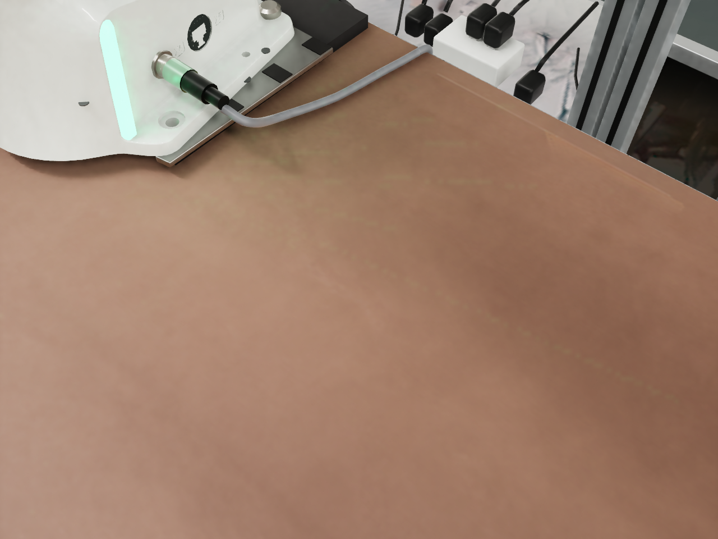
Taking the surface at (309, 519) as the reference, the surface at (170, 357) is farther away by five centimetres.
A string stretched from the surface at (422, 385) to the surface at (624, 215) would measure seventeen centimetres.
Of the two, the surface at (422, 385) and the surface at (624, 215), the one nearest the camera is the surface at (422, 385).
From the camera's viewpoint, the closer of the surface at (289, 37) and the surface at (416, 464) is the surface at (416, 464).
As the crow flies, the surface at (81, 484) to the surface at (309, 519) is eleven centimetres.
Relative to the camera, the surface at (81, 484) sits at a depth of thirty-three centimetres.
